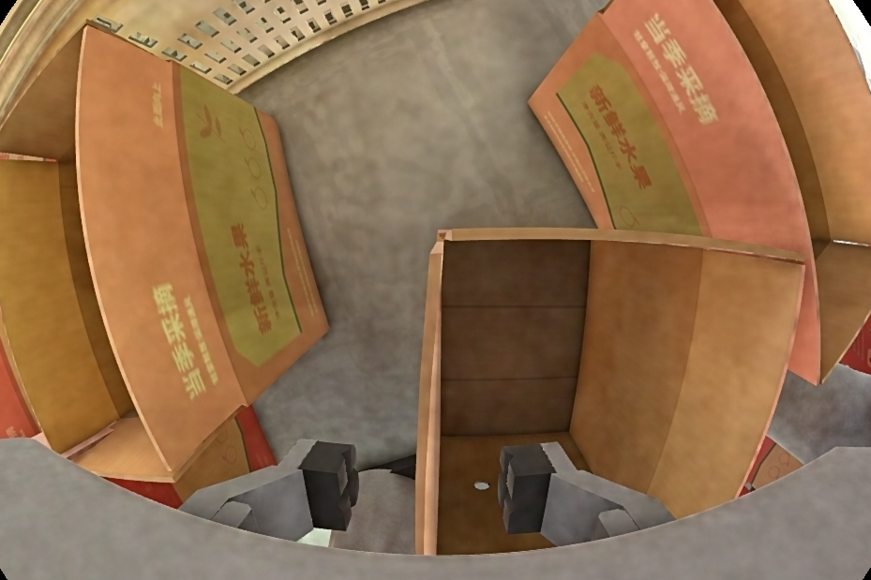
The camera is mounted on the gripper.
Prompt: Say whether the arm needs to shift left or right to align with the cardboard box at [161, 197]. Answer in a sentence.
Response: Relative to my fingers, the cardboard box at [161, 197] is on my left.

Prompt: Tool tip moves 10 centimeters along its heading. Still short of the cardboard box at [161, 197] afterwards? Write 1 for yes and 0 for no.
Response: 0

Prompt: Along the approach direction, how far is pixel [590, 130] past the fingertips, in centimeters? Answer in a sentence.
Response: In the gripper's forward direction, the gap from the tips to pixel [590, 130] measures 19.4 centimeters.

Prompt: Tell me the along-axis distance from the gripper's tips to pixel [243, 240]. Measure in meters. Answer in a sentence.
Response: The remaining forward travel before the fingers are even with pixel [243, 240] is 0.170 meters.

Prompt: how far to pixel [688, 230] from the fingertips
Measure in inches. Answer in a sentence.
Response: Pixel [688, 230] lies roughly 9.4 inches from the fingertips.

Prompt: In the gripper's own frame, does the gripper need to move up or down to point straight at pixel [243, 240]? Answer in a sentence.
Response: For pointing at pixel [243, 240], the required vertical shift in the gripper's frame is up.

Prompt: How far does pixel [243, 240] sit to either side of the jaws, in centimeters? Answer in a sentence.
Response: The arm's lateral step to align the jaws with pixel [243, 240] is 15.3 centimeters to the left.

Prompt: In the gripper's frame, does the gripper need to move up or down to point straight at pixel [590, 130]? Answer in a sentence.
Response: In the end effector's frame, the vertical direction toward pixel [590, 130] is up.

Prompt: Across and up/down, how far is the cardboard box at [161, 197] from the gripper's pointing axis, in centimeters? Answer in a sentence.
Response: The in-plane displacement from the gripper axis to the cardboard box at [161, 197] amounts to 16.2 centimeters to the left and 9.8 centimeters up.

